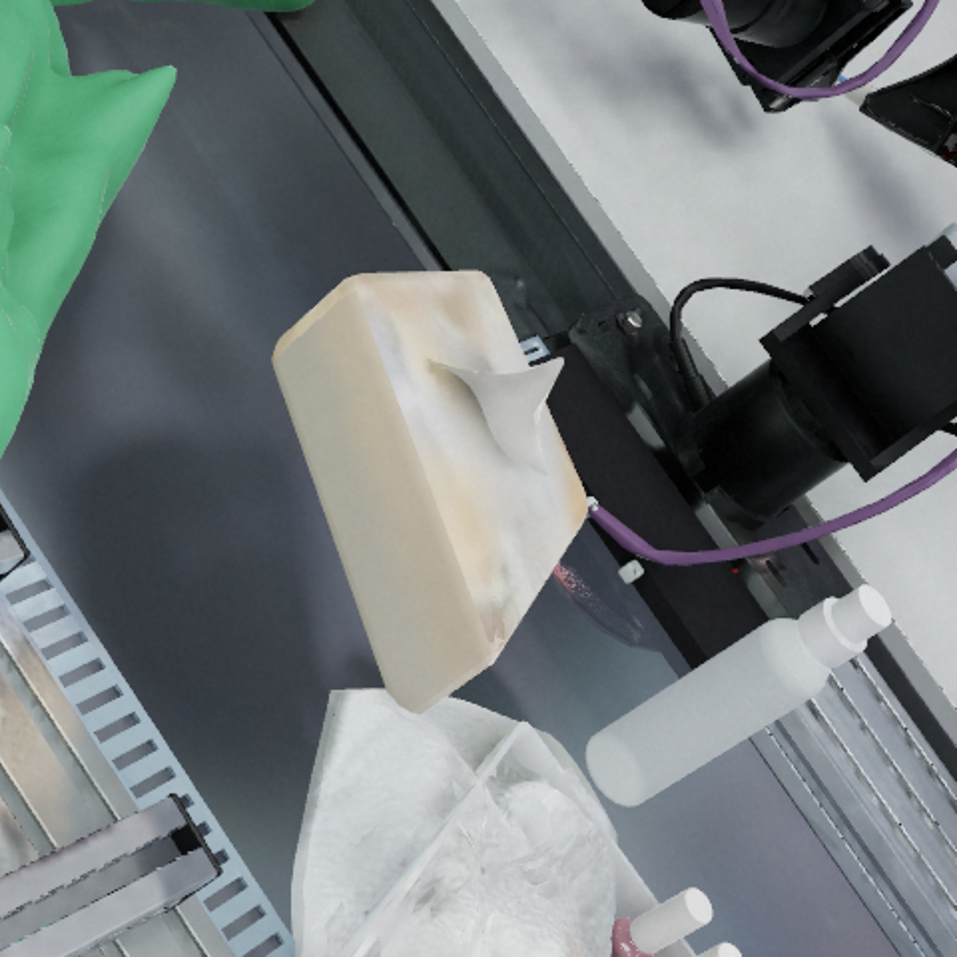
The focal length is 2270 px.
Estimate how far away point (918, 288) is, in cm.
102.5
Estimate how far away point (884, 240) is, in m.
1.424
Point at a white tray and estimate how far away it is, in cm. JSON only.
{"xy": [631, 898], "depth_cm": 85.4}
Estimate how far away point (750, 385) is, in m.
1.065
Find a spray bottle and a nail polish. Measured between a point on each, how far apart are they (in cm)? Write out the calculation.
Spray bottle: pixel (652, 734), depth ≈ 90.5 cm
Nail polish: pixel (644, 934), depth ≈ 82.5 cm
Offset across the image ≈ 6.5 cm
Depth offset = 90.5 - 82.5 = 8.0 cm
Straight-line distance = sqrt(offset across the image^2 + depth offset^2) = sqrt(6.5^2 + 8.0^2) = 10.3 cm
